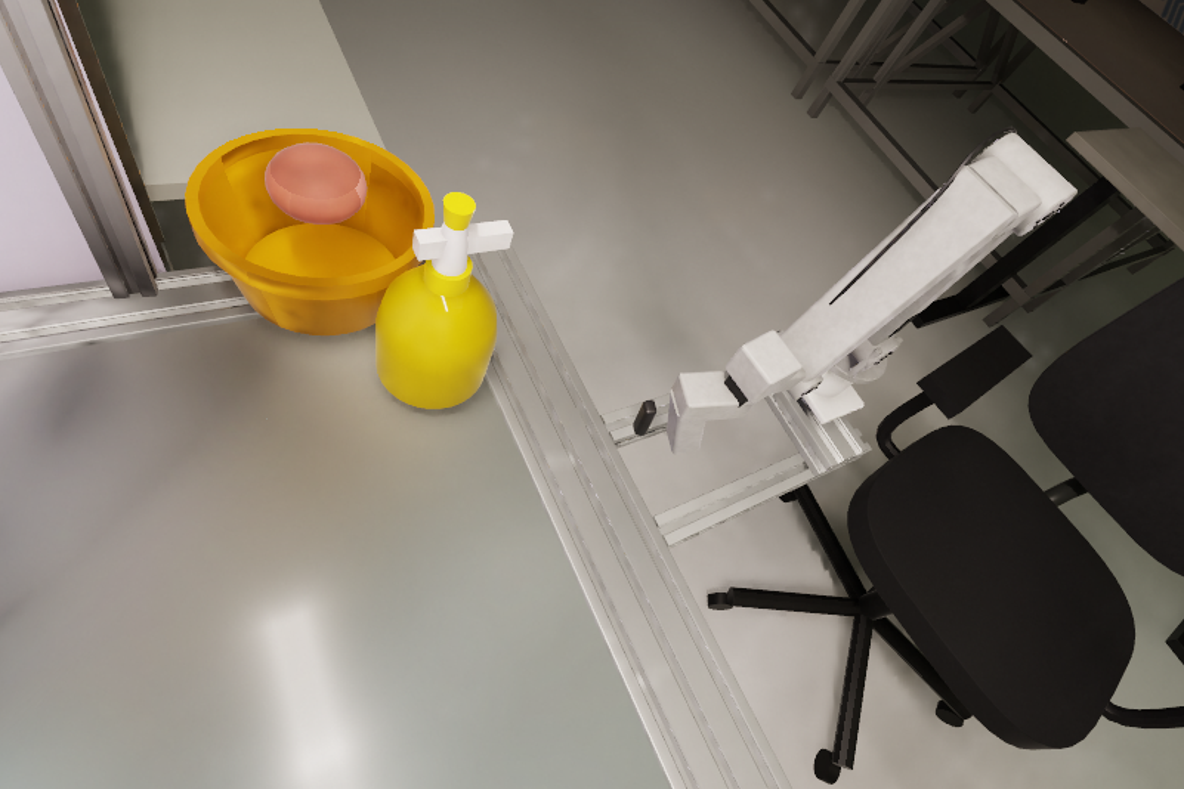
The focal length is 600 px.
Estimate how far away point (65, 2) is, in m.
0.420
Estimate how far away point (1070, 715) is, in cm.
91.8
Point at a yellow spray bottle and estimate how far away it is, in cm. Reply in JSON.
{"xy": [414, 356], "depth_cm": 46.4}
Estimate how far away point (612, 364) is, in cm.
160.6
